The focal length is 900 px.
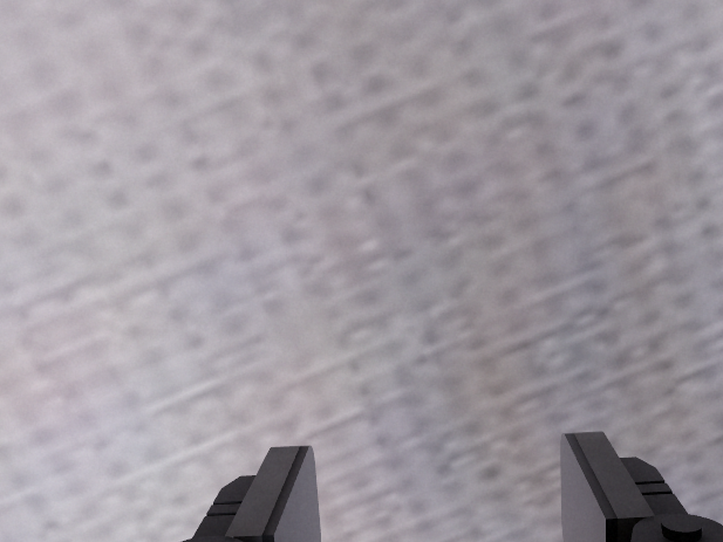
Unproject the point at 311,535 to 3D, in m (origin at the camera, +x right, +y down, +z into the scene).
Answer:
(-0.008, 0.044, 0.147)

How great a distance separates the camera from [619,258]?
0.796 ft

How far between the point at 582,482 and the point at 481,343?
0.382ft

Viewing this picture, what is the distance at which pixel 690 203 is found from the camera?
24.0 cm

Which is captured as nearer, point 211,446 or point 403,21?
point 403,21

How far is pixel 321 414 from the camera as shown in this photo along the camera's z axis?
0.817 ft

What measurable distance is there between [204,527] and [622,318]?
6.02 inches

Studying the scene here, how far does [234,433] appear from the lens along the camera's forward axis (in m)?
0.249

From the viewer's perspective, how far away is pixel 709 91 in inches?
9.14

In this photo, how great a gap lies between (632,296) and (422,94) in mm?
81

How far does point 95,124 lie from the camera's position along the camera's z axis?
0.736ft

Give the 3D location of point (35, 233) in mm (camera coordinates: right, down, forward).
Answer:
(-80, -9, 230)

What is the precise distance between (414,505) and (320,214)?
0.090 meters

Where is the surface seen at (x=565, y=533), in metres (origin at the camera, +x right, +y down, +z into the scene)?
(0.035, 0.045, 0.150)

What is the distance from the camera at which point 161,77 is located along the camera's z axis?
0.730 feet

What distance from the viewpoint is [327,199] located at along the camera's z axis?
233mm

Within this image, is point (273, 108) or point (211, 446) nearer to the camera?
point (273, 108)

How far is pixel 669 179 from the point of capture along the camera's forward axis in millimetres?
238

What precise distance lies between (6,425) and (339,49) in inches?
5.14

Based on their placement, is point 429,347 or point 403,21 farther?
point 429,347

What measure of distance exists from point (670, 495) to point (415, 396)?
0.124 meters
